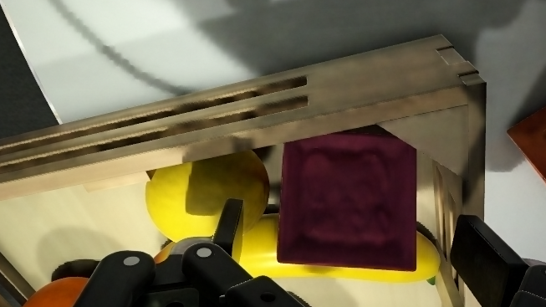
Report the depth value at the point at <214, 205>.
17.1cm

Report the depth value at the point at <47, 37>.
19.0cm

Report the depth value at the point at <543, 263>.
12.7cm

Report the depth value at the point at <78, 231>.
25.6cm

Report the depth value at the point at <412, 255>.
15.4cm

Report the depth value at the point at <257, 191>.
17.9cm

